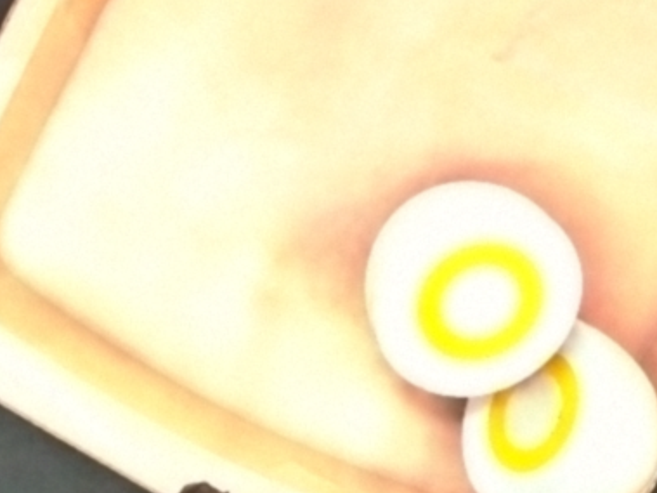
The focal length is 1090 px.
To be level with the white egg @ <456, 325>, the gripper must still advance five centimetres.
